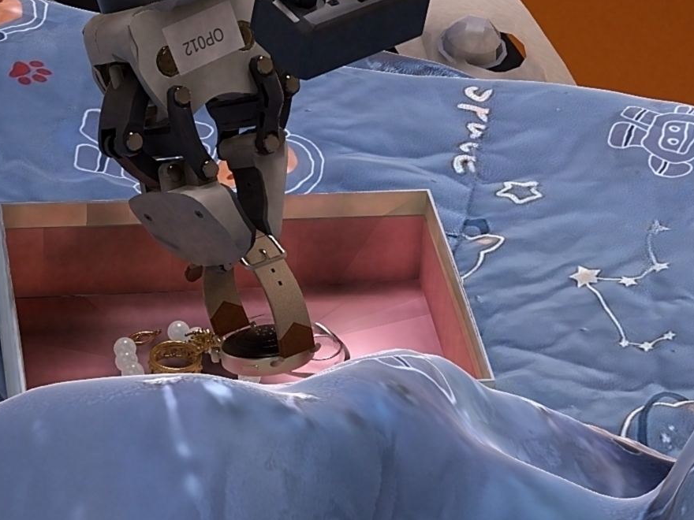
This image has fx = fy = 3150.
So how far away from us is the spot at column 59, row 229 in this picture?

1.43 meters

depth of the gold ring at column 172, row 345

1.41 meters

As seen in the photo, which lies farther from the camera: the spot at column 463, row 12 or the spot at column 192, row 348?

The spot at column 463, row 12

